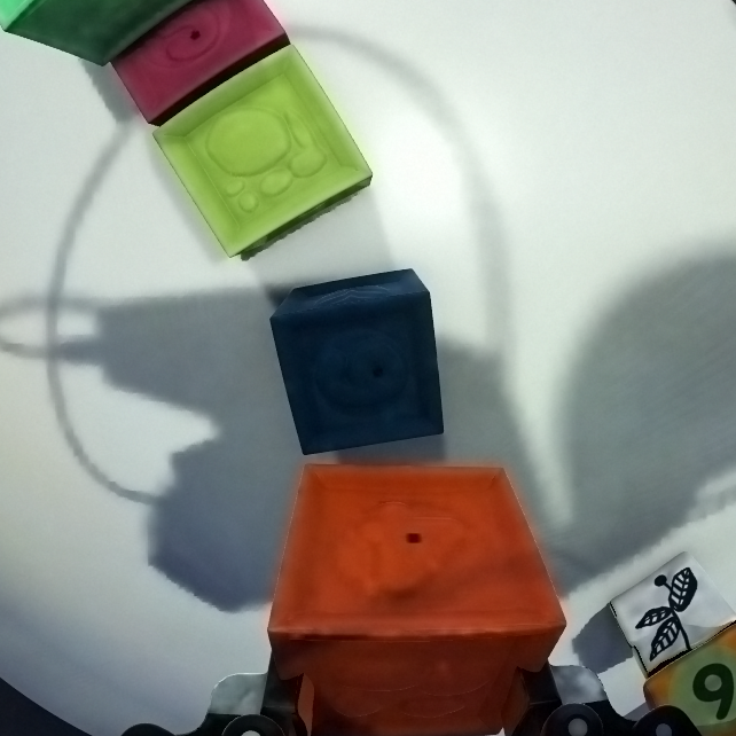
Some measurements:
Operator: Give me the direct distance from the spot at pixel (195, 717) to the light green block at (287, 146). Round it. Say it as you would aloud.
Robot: twenty inches
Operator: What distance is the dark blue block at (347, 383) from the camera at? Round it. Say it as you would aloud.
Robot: six inches
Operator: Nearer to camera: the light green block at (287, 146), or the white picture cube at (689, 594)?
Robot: the light green block
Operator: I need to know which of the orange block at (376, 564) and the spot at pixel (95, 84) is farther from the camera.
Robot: the spot at pixel (95, 84)
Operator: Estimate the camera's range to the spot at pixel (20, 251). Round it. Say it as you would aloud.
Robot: seven inches
